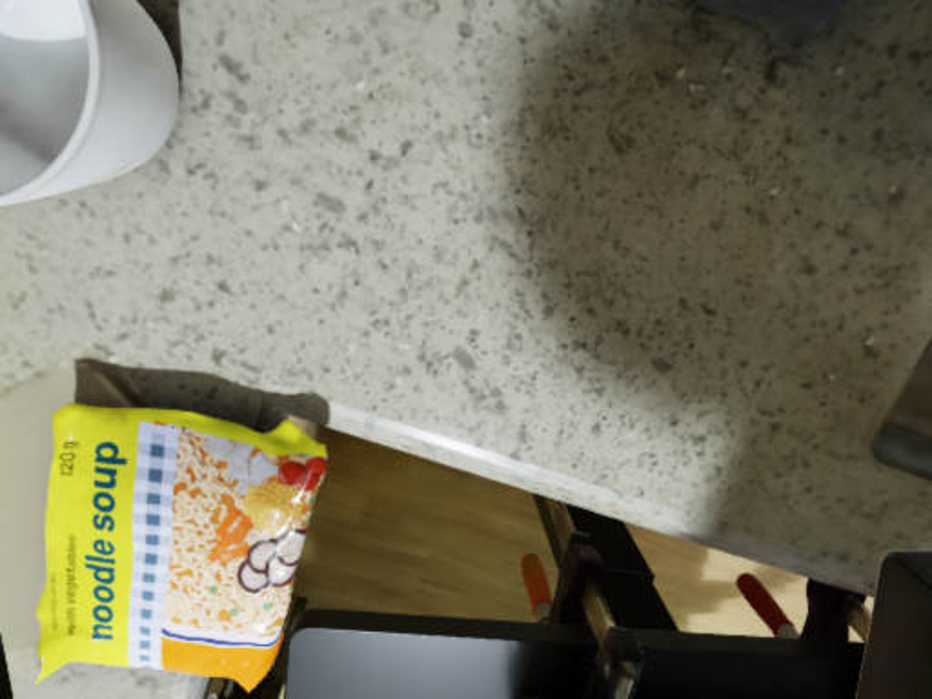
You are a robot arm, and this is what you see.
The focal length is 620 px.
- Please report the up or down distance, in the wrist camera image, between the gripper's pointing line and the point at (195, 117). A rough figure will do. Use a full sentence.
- In the end effector frame, the vertical misalignment between the approach axis and the point at (195, 117) is 0.08 meters up.
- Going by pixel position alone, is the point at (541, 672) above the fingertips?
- No.
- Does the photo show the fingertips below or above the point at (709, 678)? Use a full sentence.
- The fingertips appear above the point at (709, 678) in the photo.
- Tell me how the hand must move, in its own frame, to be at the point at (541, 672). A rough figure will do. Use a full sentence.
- The fingertips will meet the point at (541, 672) after a gripper-frame move of 0.05 meters to the right, 0.26 meters down and 0.29 meters forward.
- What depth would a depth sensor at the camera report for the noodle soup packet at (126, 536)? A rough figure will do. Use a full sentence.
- The camera's distance to the noodle soup packet comes out to 0.31 meters.
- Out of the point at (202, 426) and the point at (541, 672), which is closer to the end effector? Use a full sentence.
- Between the point at (202, 426) and the point at (541, 672), the closer to the fingers is the point at (202, 426).
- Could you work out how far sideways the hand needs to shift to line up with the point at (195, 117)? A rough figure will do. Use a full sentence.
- The lateral shift required before the jaws line up with the point at (195, 117) is 0.13 meters to the left.
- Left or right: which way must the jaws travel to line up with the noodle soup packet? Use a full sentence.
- To grasp the noodle soup packet, the jaws have to slide left.
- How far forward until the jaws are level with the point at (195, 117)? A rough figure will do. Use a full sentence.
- The along-axis distance from the fingertips to the point at (195, 117) works out to 0.25 meters.
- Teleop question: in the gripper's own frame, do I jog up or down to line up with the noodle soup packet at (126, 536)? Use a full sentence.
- In the gripper's frame, the vertical direction toward the noodle soup packet at (126, 536) is down.
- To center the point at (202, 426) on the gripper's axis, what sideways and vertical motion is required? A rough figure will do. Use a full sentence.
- The in-plane displacement from the gripper axis to the point at (202, 426) amounts to 0.13 meters to the left and 0.07 meters down.
